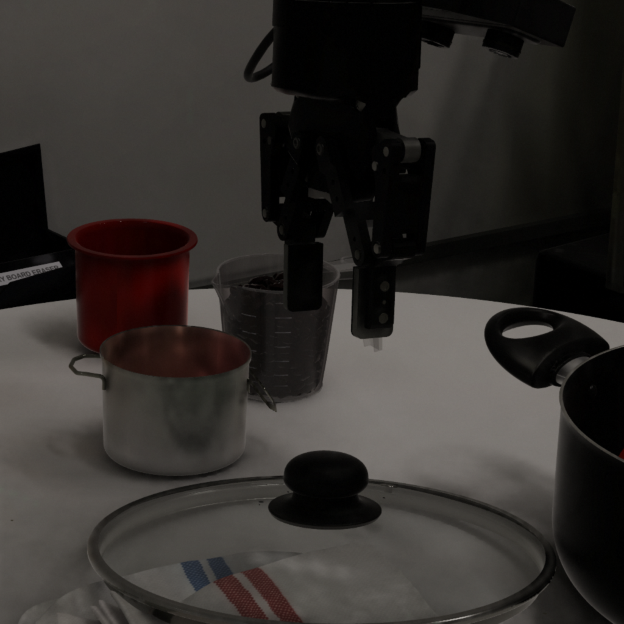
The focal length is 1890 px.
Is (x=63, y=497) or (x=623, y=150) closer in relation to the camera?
(x=63, y=497)

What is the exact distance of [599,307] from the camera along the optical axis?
7.154 feet

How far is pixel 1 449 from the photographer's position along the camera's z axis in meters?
1.18

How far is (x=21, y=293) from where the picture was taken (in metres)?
1.72

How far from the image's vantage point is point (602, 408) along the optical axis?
108.7cm

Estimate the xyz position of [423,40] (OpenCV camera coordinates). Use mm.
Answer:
(60, -145, 1011)

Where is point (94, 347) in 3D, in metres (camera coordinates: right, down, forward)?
(-0.153, 0.025, 1.328)

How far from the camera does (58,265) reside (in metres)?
1.78

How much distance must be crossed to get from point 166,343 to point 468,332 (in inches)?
11.48

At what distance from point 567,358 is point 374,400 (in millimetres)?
219

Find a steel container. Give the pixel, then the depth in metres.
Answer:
(197, 397), 1.126 metres

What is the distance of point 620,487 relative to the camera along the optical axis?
93.8cm

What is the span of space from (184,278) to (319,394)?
0.13m

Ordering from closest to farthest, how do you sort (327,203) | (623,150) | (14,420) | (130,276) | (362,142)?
(362,142), (327,203), (14,420), (130,276), (623,150)

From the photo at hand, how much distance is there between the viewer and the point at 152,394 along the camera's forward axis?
1.12m

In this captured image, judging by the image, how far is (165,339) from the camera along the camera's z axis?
1205 millimetres

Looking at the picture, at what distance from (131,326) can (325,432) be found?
0.581 ft

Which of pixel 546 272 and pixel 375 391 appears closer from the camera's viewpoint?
pixel 375 391
